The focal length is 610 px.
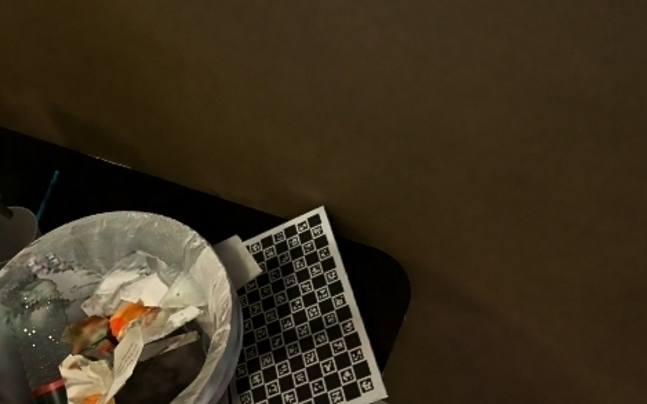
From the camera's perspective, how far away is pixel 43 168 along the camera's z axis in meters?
1.110

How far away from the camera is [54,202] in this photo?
3.465 feet

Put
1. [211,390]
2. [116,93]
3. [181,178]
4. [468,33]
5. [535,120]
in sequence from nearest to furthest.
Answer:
[211,390] < [468,33] < [535,120] < [116,93] < [181,178]

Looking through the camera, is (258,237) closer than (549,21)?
No

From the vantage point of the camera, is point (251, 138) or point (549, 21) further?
point (251, 138)

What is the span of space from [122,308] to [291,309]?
258 mm

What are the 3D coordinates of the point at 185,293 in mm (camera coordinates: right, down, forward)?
(-152, 99, 660)

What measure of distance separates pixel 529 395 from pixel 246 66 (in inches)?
29.74

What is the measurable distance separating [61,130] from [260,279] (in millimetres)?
520

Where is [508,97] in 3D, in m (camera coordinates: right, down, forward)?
(0.189, -0.109, 0.646)

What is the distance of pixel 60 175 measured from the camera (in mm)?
1096

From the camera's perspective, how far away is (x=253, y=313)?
2.863 feet

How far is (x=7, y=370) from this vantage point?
608 mm

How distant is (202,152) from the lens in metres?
0.965

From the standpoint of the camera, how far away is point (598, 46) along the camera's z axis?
56.5 cm

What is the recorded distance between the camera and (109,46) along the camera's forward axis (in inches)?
33.74

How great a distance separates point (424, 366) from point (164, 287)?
68.3 cm
